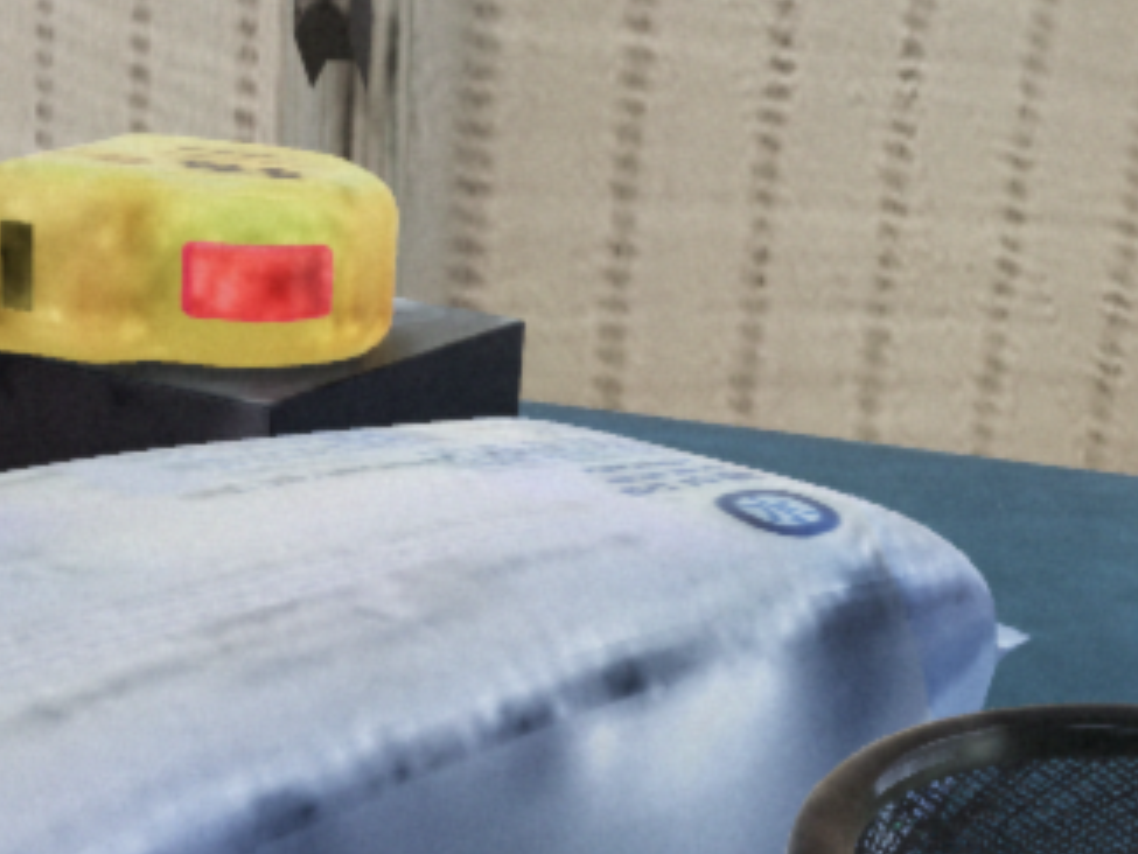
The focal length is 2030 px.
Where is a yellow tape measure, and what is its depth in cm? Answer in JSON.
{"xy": [232, 288], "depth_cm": 36.4}
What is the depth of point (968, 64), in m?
0.847
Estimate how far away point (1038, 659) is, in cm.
50.2
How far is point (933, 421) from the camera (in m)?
0.898
